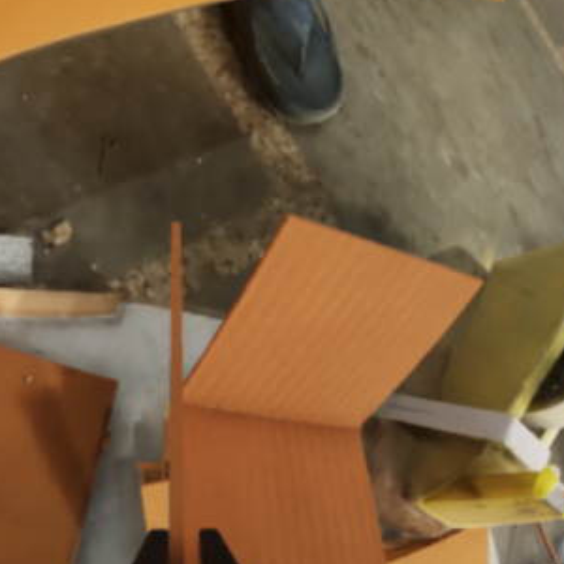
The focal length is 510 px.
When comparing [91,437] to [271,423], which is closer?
[271,423]

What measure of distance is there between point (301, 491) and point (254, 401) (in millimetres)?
57

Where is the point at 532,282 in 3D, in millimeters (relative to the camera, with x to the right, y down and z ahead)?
(218, 9, 411)

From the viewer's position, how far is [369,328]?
0.842 ft

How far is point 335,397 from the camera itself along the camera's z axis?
28.9 centimetres

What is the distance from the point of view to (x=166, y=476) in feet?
1.059

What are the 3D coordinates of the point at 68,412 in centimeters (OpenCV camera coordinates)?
(-14.4, 9.7, 33.2)

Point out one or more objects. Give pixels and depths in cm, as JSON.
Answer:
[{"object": "tan strip", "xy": [96, 303], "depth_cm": 37.0}]

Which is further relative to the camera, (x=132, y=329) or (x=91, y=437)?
(x=132, y=329)

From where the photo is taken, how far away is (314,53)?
51.6 centimetres

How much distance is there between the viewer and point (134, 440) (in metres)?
0.373

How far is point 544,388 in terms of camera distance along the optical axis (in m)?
0.357

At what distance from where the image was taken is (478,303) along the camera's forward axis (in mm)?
461

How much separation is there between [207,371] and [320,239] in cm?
8.9

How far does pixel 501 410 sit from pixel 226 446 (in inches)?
8.47

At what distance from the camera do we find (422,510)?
1.239 ft

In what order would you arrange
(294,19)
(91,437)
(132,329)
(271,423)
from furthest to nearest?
1. (294,19)
2. (132,329)
3. (91,437)
4. (271,423)

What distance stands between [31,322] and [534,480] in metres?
0.370
